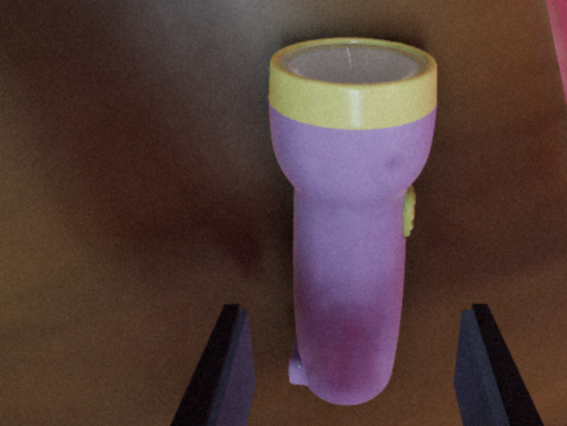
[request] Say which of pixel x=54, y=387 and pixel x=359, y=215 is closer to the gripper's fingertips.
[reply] pixel x=359, y=215
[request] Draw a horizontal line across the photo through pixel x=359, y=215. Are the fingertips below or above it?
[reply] below
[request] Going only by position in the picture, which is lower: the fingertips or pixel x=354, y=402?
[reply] pixel x=354, y=402
